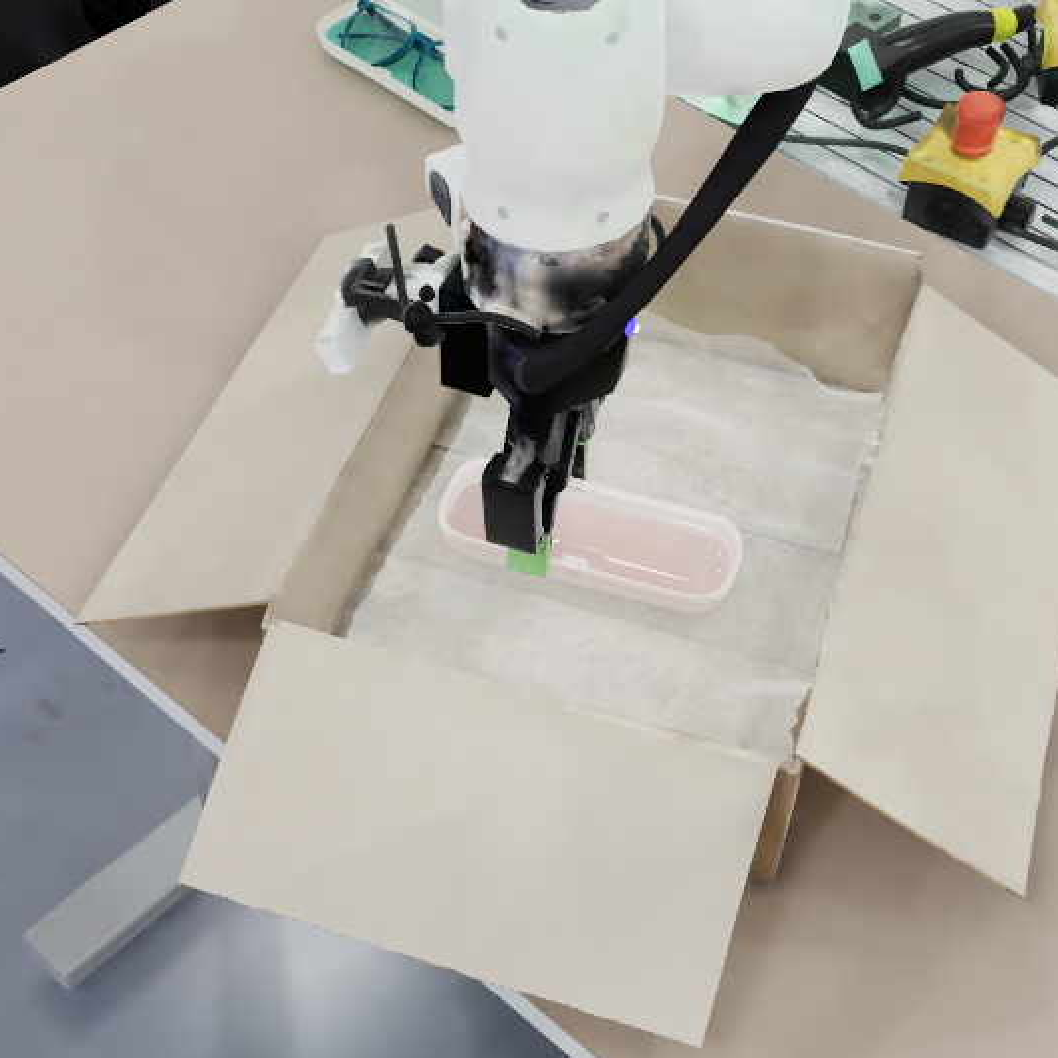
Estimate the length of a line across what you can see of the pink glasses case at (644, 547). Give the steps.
Actual span ≈ 5.7 cm
Edge pixels: (632, 599), (657, 500)
Span in pixels = √((657 − 632)² + (599 − 500)²) = 102 px
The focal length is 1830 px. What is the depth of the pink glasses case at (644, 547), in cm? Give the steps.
Distance = focal length × actual span / span in pixels = 1830 × 5.7 / 102 = 102.3 cm
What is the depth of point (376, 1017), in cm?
181.4
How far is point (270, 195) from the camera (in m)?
1.223
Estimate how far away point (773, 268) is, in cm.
105.7
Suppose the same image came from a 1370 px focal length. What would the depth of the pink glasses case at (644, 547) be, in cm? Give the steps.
Distance = focal length × actual span / span in pixels = 1370 × 5.7 / 102 = 76.6 cm
